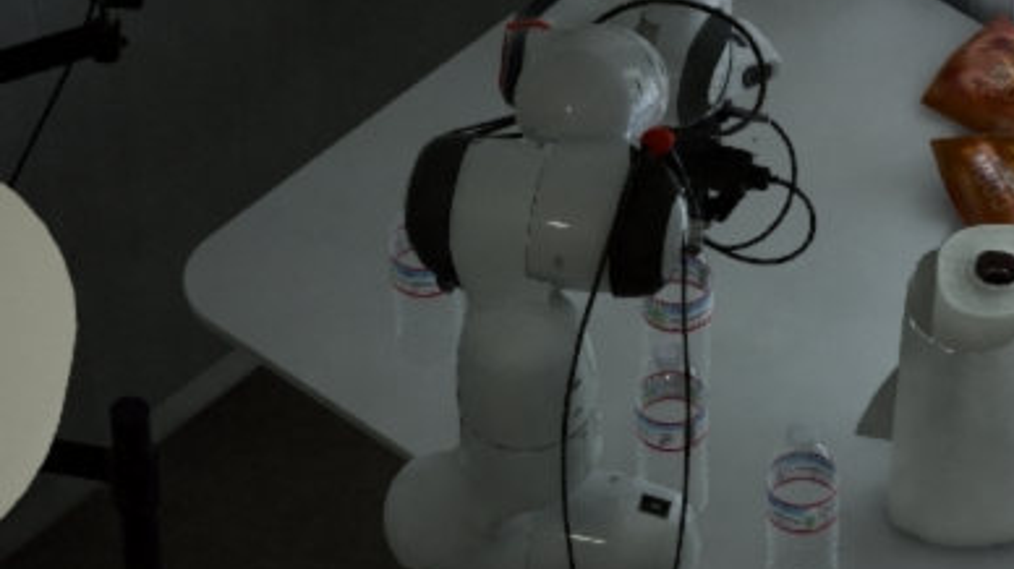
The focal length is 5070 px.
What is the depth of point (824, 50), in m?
5.005
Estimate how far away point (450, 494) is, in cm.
402.8
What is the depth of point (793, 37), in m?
5.018
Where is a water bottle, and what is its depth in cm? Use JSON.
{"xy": [803, 557], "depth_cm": 444.6}
